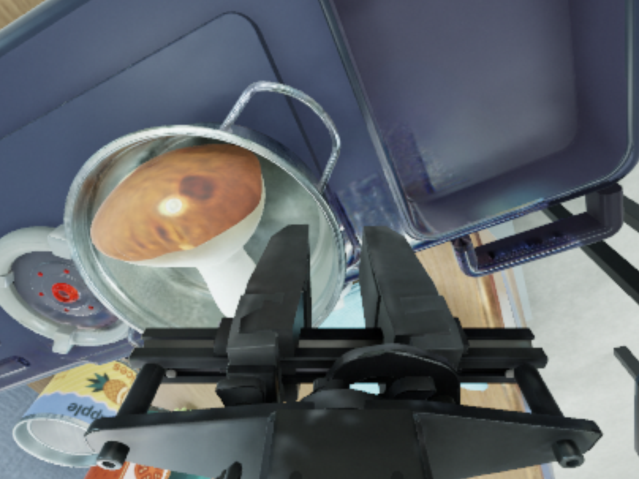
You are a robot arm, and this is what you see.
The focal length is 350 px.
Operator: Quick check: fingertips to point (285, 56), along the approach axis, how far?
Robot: 0.047 m
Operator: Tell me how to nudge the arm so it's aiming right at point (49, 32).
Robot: left 0.107 m, then up 0.068 m
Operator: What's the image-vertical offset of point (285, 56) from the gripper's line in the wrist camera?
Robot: up 0.060 m
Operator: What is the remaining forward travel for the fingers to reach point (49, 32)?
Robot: 0.049 m
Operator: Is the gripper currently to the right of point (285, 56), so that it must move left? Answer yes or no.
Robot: yes
